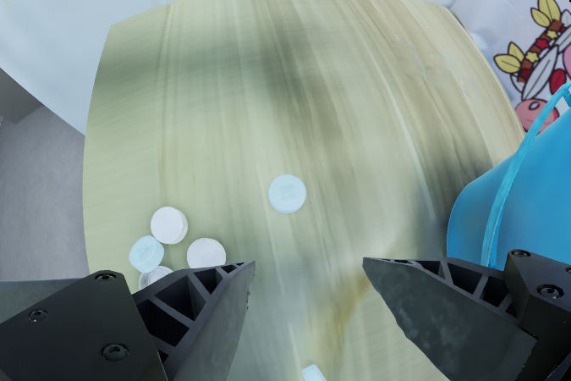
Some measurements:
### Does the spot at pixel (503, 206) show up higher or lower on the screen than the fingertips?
higher

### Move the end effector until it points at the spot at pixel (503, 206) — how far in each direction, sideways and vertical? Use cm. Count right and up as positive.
13.8, 1.9

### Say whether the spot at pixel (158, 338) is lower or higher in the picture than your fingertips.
lower

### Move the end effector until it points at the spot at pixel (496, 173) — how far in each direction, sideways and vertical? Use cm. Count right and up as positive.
18.3, 4.2

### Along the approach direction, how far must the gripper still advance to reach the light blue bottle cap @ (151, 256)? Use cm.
7.3

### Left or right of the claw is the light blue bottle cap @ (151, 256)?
left

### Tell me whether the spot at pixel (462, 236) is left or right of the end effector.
right

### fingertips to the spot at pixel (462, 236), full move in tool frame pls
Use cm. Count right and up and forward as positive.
16.0, -1.9, 7.7

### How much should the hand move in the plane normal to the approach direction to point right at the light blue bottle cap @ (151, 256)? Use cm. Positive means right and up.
-11.7, -2.9

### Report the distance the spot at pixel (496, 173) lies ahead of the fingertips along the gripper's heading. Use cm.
5.7

